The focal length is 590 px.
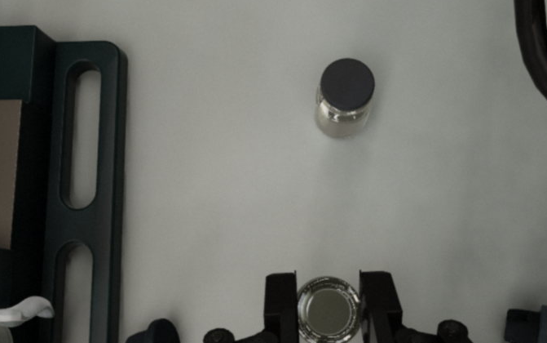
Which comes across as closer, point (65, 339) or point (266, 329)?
point (266, 329)

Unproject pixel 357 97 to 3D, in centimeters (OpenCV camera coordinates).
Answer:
(2.9, -2.6, 20.6)

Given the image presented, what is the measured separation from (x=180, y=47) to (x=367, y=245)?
0.366 ft

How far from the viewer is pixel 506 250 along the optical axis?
8.80 inches

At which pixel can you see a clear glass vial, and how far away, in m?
(319,308), 0.196 m

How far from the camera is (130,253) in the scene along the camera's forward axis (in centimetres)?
22.8

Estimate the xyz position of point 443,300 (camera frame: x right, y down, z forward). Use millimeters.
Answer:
(64, 48, 220)

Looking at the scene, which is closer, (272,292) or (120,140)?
(272,292)

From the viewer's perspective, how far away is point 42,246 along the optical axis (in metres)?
0.220

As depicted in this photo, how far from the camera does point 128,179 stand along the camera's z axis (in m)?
0.235

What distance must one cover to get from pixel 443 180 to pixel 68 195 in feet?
0.481

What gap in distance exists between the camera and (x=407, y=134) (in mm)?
236

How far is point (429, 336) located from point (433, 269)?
0.259ft

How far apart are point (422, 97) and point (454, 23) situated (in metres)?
0.036

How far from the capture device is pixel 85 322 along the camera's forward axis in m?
0.222

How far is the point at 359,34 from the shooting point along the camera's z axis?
24.7 cm

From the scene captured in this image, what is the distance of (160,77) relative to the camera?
0.245 metres
